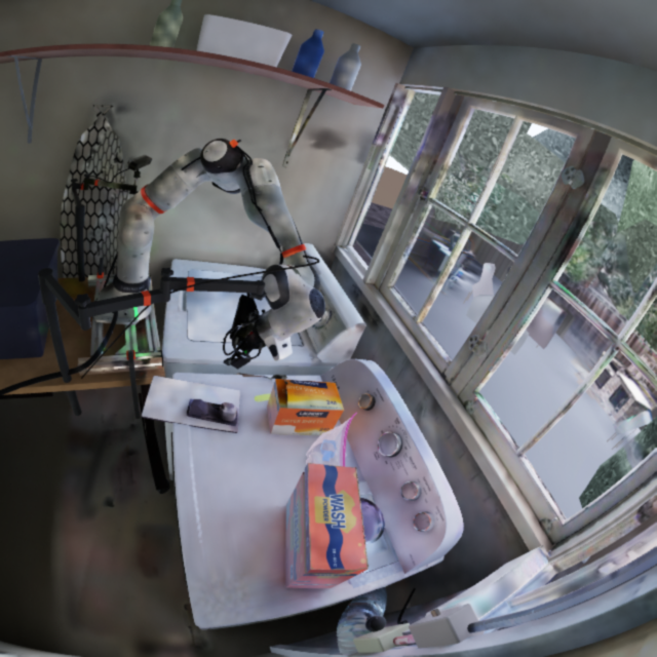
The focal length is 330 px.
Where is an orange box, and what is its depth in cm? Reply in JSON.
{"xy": [288, 397], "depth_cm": 83.6}
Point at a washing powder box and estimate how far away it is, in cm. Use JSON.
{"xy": [315, 549], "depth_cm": 46.2}
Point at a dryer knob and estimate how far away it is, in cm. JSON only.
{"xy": [394, 445], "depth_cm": 82.3}
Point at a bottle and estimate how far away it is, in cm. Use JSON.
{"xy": [350, 71], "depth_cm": 104.2}
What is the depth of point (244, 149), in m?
1.28
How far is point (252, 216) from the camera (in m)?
0.81
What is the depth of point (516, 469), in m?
0.77
